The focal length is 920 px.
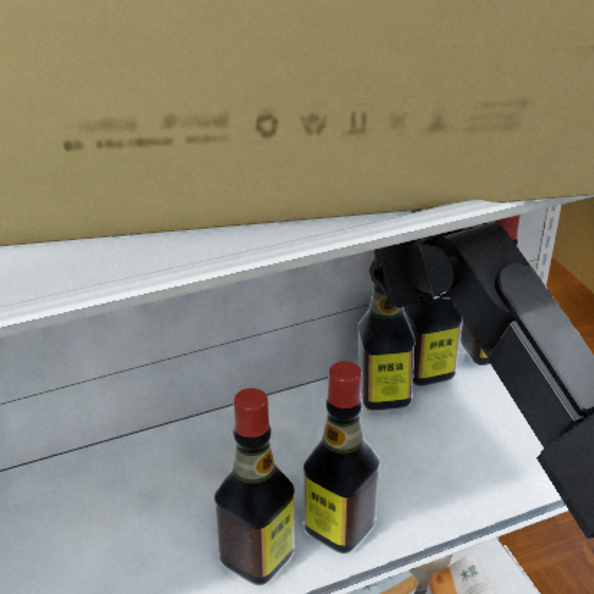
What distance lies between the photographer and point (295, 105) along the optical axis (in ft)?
1.996

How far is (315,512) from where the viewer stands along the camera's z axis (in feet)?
3.001

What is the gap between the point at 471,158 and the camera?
0.655 meters

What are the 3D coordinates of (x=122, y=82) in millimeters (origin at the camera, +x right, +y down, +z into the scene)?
(-110, -135, 580)

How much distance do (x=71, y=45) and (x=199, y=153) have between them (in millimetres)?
108

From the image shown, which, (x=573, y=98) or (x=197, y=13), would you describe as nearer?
(x=197, y=13)

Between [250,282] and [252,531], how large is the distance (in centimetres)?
28.5

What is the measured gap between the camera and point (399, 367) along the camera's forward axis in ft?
3.483

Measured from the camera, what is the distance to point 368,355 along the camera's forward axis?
1.051 metres

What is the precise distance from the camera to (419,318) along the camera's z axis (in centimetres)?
108.3

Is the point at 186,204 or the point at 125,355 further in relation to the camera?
the point at 125,355

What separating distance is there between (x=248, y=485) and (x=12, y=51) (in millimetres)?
444

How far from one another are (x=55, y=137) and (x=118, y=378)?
46.7cm

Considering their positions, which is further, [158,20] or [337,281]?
[337,281]

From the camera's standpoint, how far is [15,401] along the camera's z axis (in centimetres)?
97.9

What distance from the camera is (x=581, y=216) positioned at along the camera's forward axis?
277.9cm

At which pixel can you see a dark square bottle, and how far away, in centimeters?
(239, 506), 84.6 centimeters

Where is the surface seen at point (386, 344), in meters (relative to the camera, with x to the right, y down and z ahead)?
(0.101, 0.054, 1.043)
